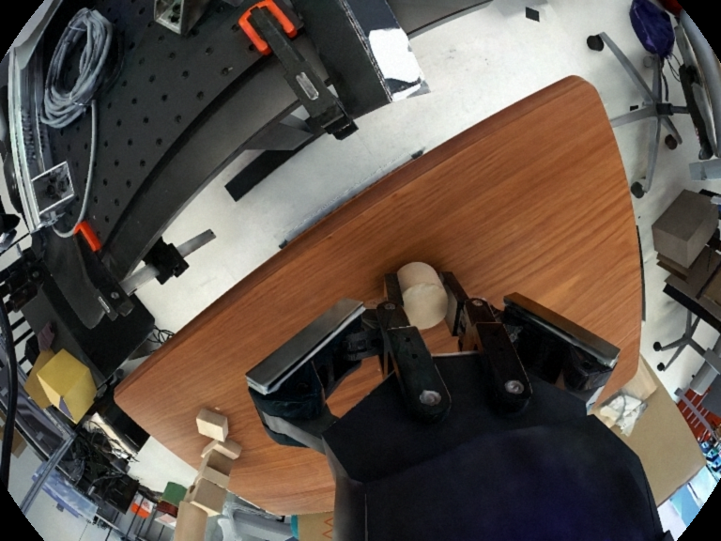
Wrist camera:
If I drew a straight line from the carton located at 668,232 to the coiled grey cable located at 86,100, how long would it be (cm)? A rough figure will do. -> 175 cm or so.
Compute the depth of the coiled grey cable located at 86,100 in camera coordinates. Use cm. A rough figure will do. -> About 14 cm from the camera.
Checking: how far is point 36,246 from my camera right now (cm)? A rough figure will do. -> 21 cm, roughly.
What's the range from the camera to the yellow cube located at 62,379 (cm)? A rough figure will do. -> 60 cm.
How much distance separates the camera from the carton located at 668,232 (cm)? A rough figure will do. -> About 75 cm.
How far off is the grey chair located at 616,120 from whoever took this picture (cm)? A rough figure will do. -> Maybe 62 cm.
